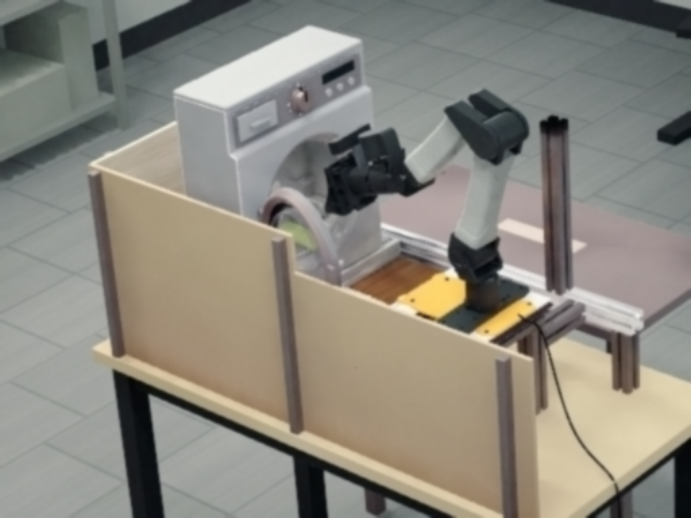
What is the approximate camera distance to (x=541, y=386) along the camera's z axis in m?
4.334

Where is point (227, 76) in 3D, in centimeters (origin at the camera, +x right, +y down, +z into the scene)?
(-22.1, -34.2, 432.8)

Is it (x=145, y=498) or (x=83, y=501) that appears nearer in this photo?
(x=145, y=498)

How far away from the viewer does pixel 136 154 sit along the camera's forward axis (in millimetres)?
4575

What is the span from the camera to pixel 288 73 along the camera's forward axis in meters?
4.319

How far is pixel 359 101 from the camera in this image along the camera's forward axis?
445.4 centimetres

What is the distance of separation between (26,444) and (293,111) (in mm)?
1770

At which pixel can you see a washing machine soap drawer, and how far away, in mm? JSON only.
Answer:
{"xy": [253, 120], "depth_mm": 4256}

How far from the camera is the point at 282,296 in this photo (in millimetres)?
4207

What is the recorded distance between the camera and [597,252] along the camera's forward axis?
16.073ft

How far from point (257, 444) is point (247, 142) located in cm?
159.2

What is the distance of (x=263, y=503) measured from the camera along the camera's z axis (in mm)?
5474

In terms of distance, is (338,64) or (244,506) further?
(244,506)

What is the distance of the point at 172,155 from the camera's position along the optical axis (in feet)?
15.258

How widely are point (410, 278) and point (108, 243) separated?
0.599m

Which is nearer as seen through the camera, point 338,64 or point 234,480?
point 338,64

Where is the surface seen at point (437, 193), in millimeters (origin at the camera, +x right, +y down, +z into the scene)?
(208, -147, 5205)

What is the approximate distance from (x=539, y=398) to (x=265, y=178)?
65.7cm

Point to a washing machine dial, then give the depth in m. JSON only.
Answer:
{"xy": [297, 104], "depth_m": 4.322}
